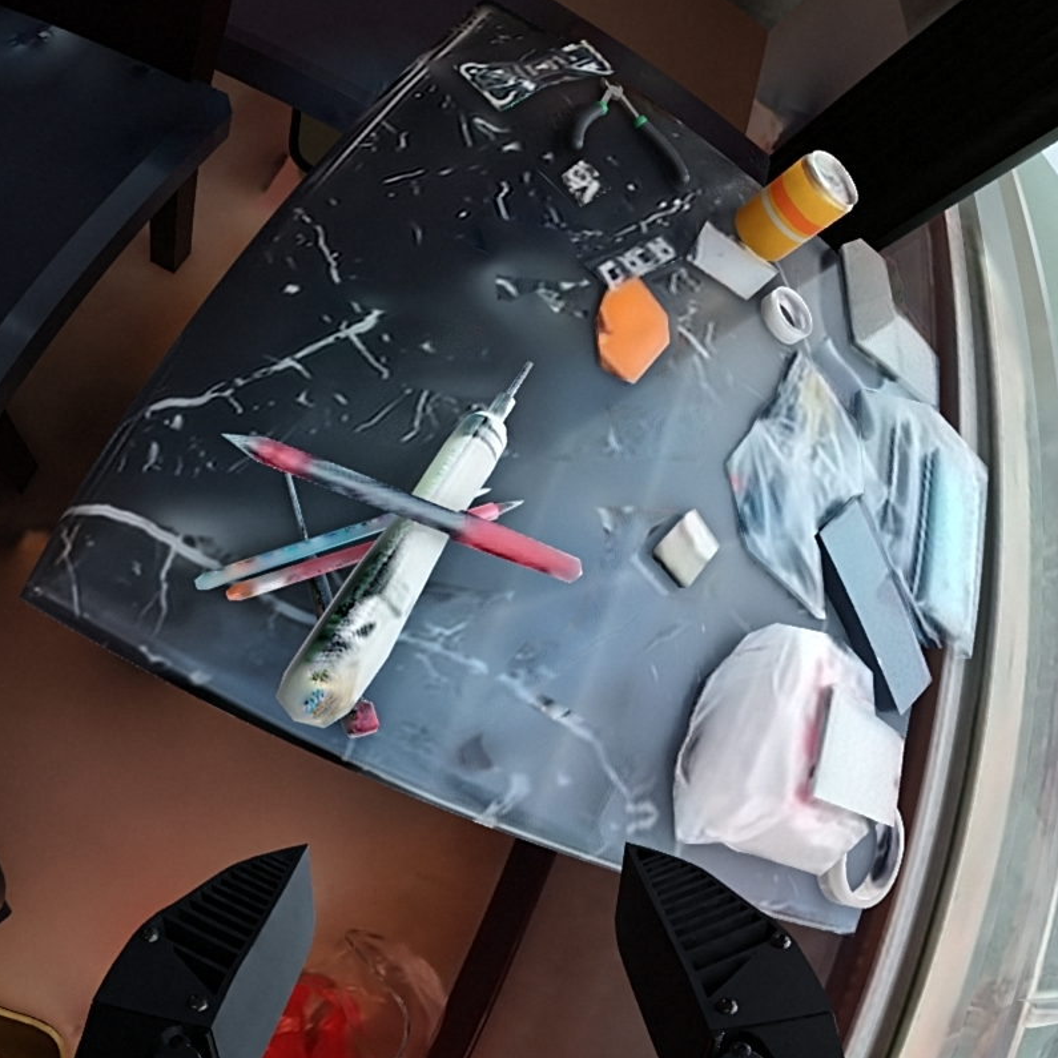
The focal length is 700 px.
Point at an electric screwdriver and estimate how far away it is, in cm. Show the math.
Pixel: (387, 592)
Edge pixels: (331, 601), (393, 643)
Size in pixels = sqrt((393 - 331)^2 + (643 - 601)^2) = 75 px
Real size ≈ 3.1 cm
Depth = focal length * real size / size in pixels = 700 * 3.1 / 75 = 28.9 cm
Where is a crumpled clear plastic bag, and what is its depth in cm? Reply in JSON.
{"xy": [811, 462], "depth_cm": 44.9}
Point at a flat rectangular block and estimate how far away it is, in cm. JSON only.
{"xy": [875, 606], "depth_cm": 44.6}
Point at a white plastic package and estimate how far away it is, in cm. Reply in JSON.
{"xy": [747, 800], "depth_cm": 33.1}
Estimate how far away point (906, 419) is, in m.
0.518
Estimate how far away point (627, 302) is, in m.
0.430
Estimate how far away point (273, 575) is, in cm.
29.6
